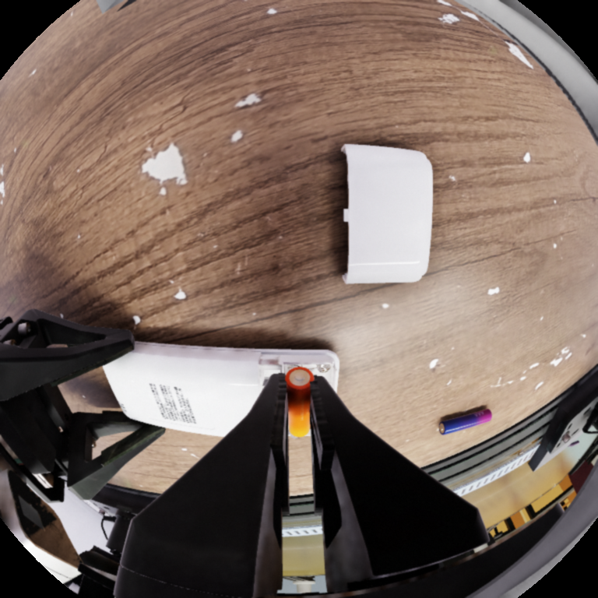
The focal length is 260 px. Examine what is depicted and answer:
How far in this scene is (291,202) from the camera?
9.6 cm

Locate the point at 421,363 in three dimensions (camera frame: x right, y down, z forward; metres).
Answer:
(0.067, 0.035, 0.125)

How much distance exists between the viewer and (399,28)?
0.204 ft

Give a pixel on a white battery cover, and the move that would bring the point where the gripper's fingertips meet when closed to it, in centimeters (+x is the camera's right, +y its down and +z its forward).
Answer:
(385, 174), offset (3.0, -7.9, -1.6)

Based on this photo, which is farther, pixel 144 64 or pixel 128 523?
pixel 128 523

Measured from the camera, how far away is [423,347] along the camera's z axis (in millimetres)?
121

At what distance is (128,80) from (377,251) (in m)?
0.14

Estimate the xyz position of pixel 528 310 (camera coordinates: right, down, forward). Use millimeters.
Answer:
(143, 7, 114)

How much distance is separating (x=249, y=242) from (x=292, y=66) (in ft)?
0.26

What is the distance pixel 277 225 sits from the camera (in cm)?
9.9

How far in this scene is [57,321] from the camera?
9.7 cm

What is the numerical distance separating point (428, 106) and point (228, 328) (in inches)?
5.41

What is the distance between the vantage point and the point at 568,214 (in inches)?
3.54

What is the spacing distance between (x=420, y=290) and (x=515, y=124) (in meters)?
0.11

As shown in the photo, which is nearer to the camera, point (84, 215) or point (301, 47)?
point (301, 47)

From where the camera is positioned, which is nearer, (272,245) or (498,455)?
(272,245)

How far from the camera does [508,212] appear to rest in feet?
0.31

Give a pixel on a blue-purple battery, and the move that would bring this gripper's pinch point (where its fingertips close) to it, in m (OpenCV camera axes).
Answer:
(479,416), offset (0.128, 0.048, 0.041)

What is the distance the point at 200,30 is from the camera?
63mm
